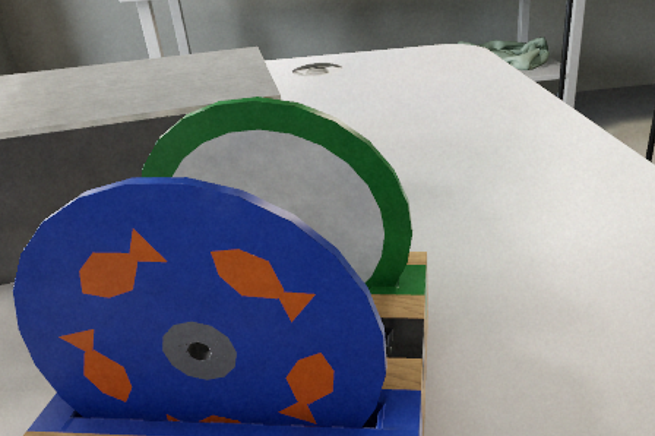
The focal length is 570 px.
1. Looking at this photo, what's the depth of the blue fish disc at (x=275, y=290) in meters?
0.167 m
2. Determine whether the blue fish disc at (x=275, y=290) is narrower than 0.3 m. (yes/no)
yes
